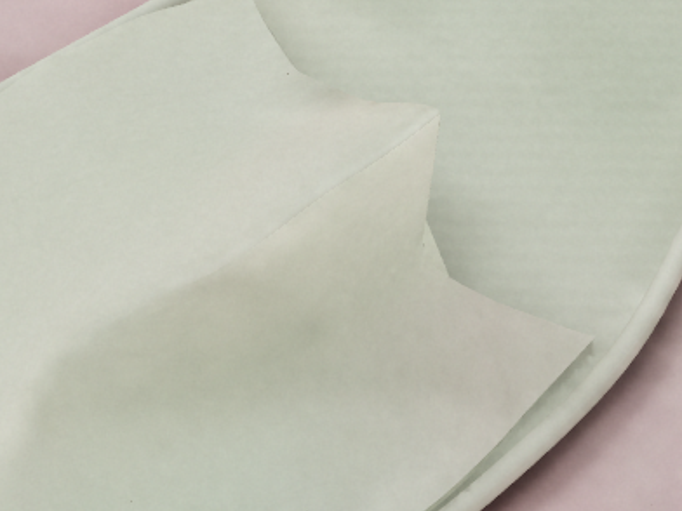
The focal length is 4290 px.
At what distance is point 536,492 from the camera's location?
65.4 cm

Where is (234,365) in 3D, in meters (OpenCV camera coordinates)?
(-0.016, 0.016, 0.632)

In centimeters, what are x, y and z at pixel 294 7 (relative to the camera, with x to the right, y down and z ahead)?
(-0.8, -4.2, 72.2)

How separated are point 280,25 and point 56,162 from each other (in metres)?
0.07

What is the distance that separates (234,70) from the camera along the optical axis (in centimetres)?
69.0

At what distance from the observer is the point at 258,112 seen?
2.190ft

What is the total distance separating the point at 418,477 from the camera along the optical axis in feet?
2.10

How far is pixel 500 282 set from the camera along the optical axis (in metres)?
0.68

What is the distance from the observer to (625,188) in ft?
2.29

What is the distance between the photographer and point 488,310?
661 mm

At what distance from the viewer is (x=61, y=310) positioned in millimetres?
630

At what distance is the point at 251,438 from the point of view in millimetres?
633

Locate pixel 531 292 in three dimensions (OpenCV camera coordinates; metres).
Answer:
(0.030, 0.006, 0.678)
